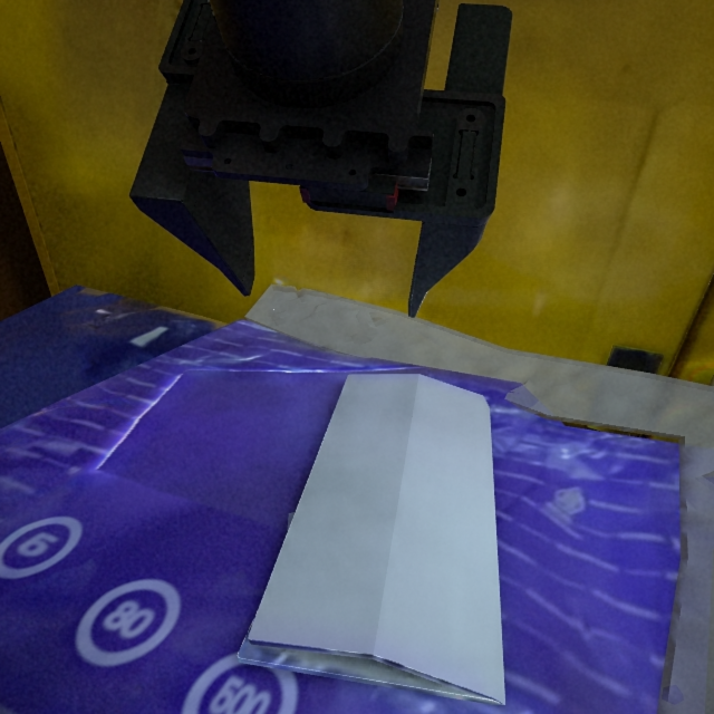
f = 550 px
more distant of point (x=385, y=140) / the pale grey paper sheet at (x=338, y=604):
the pale grey paper sheet at (x=338, y=604)
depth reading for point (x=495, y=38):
203 millimeters
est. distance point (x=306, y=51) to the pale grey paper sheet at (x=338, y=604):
197 millimeters
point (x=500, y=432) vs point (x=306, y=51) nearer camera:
point (x=306, y=51)
